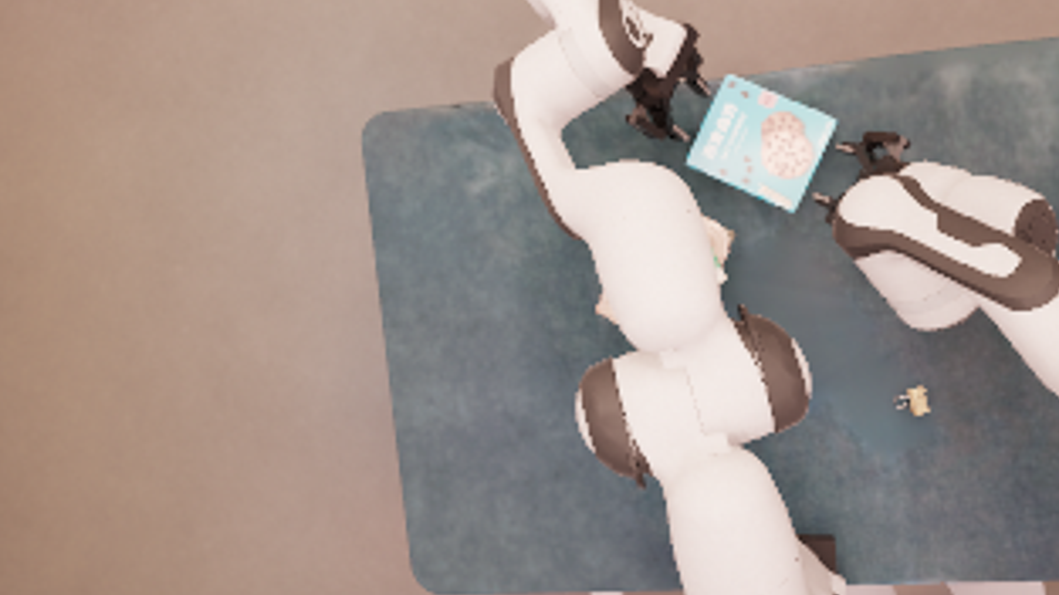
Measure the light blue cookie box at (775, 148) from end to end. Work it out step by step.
True size ≈ 15.3 cm
Endpoints: (707, 117), (814, 166)
Size in pixels = √((814 - 707)² + (166 - 117)²) = 118 px
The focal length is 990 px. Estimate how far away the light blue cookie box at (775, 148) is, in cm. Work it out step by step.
Distance from the camera = focal length × true size / size in pixels = 990 × 15.3 / 118 = 128.4 cm
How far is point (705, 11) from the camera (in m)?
2.11
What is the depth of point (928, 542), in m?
1.28
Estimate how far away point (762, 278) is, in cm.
134.9
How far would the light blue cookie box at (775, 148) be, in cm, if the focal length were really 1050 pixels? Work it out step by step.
Distance from the camera = focal length × true size / size in pixels = 1050 × 15.3 / 118 = 136.1 cm
